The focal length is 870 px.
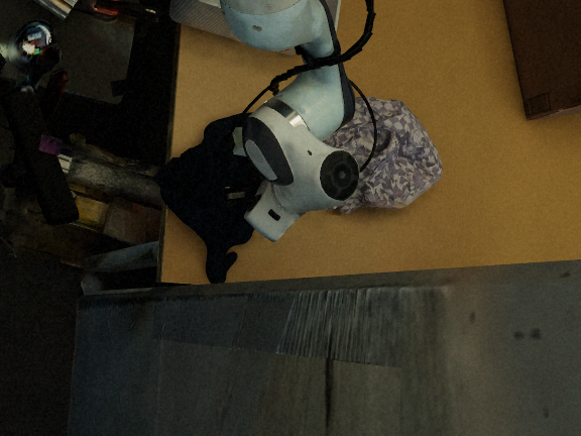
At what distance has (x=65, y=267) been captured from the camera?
2.240 meters

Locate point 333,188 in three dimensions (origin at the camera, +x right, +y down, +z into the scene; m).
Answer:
(0.059, -0.041, 1.200)

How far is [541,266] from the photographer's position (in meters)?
0.717

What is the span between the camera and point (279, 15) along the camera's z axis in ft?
3.351

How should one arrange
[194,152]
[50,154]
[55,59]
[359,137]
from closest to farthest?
1. [50,154]
2. [55,59]
3. [194,152]
4. [359,137]

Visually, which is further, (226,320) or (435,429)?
(226,320)

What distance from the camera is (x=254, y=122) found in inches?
47.80

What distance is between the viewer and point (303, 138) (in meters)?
1.206

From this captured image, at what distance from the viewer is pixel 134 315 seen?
5.769 ft

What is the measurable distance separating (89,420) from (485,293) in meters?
1.475

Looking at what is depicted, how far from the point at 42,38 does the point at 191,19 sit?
328 millimetres

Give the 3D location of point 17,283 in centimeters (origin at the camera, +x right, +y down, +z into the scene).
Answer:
(-68.6, 16.4, 218.6)

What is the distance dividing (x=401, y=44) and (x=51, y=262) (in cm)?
104.6

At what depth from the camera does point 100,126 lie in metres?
2.313

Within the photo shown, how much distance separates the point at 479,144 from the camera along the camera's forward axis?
1.932 m

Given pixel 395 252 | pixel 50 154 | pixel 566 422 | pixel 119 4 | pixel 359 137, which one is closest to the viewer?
pixel 566 422

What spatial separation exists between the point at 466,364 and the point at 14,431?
5.469 ft

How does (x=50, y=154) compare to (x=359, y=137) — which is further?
(x=359, y=137)

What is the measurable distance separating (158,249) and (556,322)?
3.468 feet

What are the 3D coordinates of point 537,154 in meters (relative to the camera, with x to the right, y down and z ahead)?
(0.573, -0.146, 2.002)

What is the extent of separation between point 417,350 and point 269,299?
1.182 ft

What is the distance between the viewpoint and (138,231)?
75.53 inches
